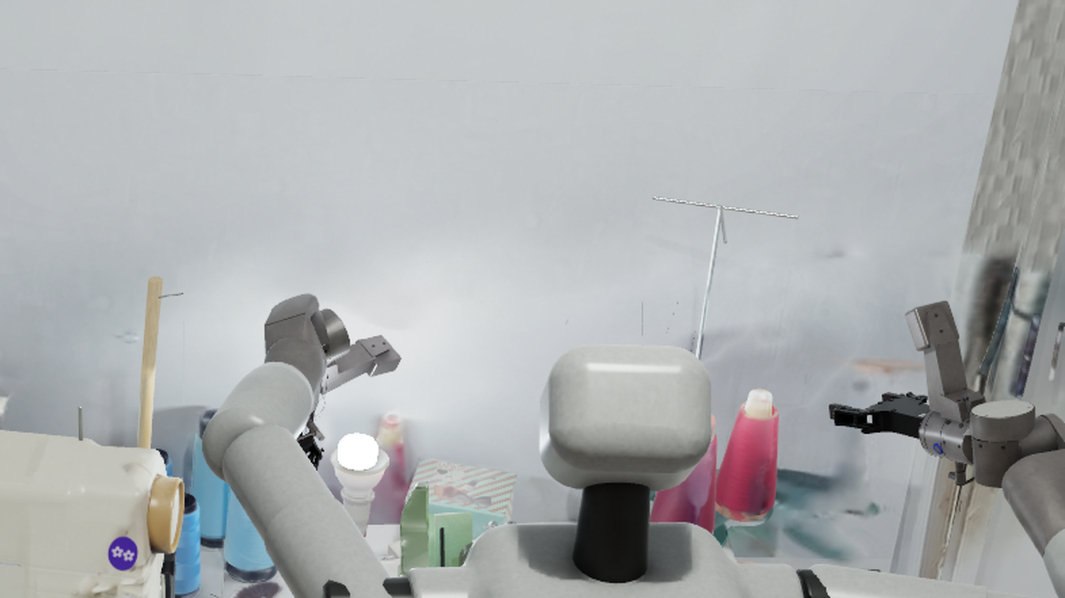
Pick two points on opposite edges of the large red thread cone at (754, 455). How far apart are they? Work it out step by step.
True size ≈ 6.6 cm
Endpoints: (724, 453), (777, 457)
Size in pixels = √((777 - 724)² + (457 - 453)²) = 53 px
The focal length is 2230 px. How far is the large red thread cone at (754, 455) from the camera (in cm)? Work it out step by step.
Depth = focal length · true size / size in pixels = 2230 · 6.6 / 53 = 277.7 cm
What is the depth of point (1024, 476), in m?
2.299
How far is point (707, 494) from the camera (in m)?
2.763
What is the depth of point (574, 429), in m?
2.001
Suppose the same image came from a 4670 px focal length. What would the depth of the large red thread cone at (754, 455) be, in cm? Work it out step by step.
Depth = focal length · true size / size in pixels = 4670 · 6.6 / 53 = 581.5 cm
